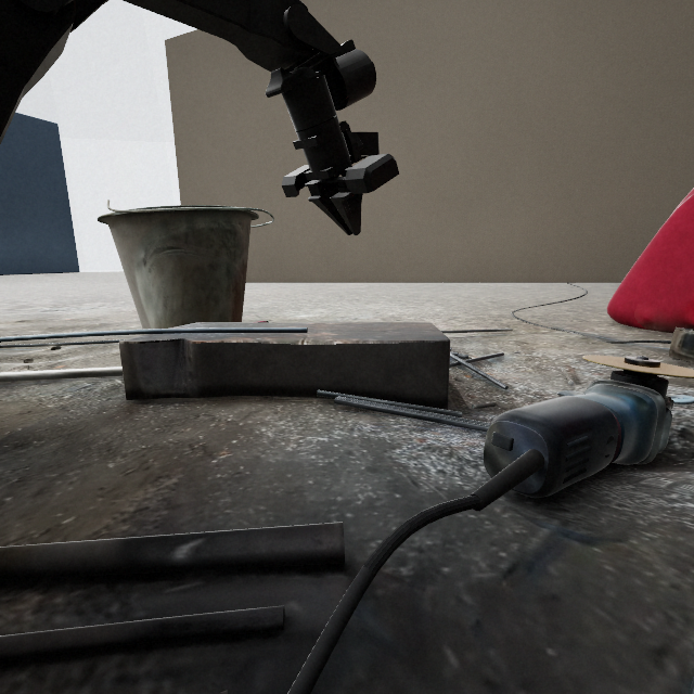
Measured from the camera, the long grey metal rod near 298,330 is 0.458 metres away.
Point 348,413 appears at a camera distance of 0.406 metres.
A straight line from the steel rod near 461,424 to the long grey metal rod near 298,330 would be 0.194 metres long.
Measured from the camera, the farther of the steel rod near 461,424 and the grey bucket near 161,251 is the grey bucket.
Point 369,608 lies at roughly 0.173 metres from the camera.
